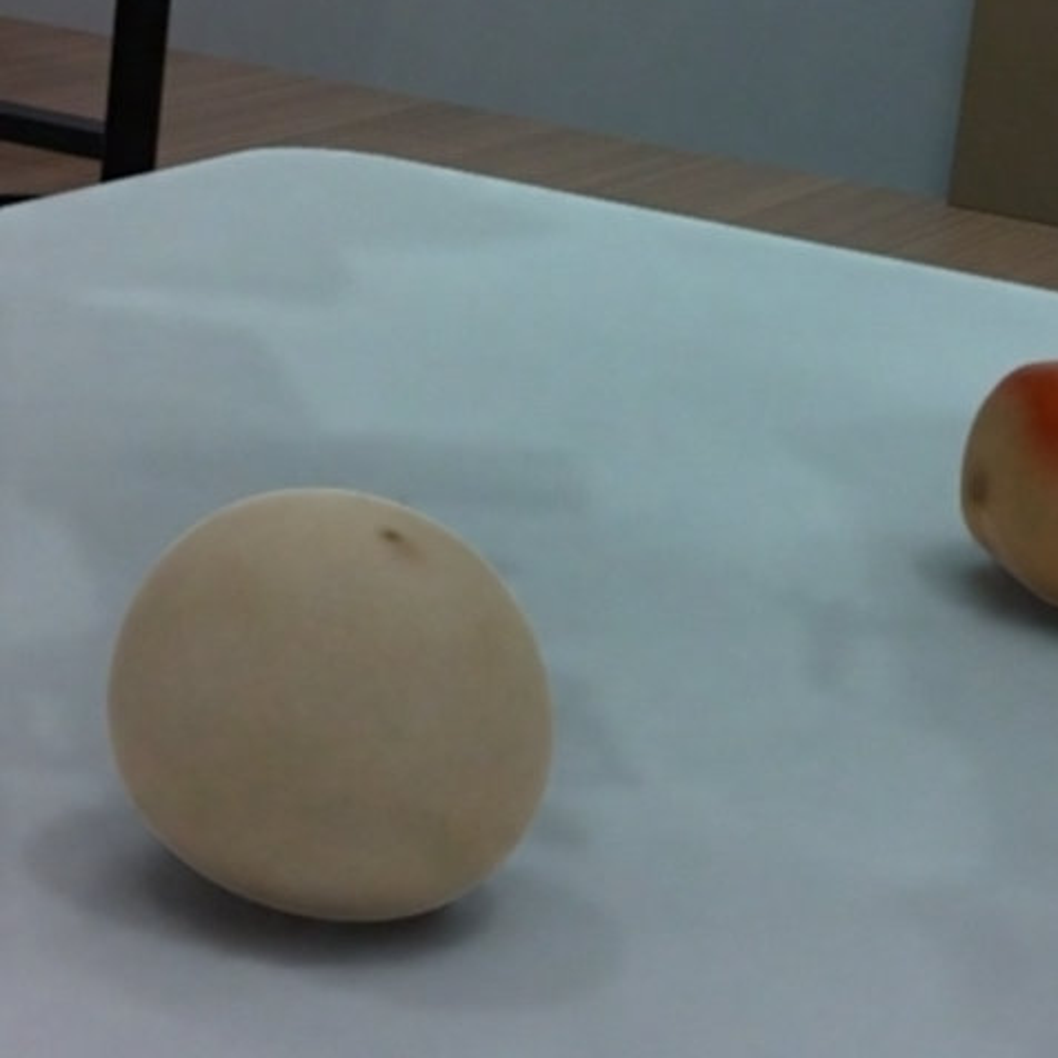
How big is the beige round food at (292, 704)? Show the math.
Physical size ≈ 5.9 cm
Edges: (106, 704), (553, 704)
Size in the image = 553 - 106 = 447 px
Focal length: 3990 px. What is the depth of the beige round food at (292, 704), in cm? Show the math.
Distance = focal length · physical size / size in the image = 3990 · 5.9 / 447 = 52.7 cm
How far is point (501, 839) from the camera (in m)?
0.525
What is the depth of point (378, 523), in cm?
52.6
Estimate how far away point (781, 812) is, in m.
0.594
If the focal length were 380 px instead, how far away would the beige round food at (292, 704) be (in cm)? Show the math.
Distance = focal length · physical size / size in the image = 380 · 5.9 / 447 = 5.0 cm
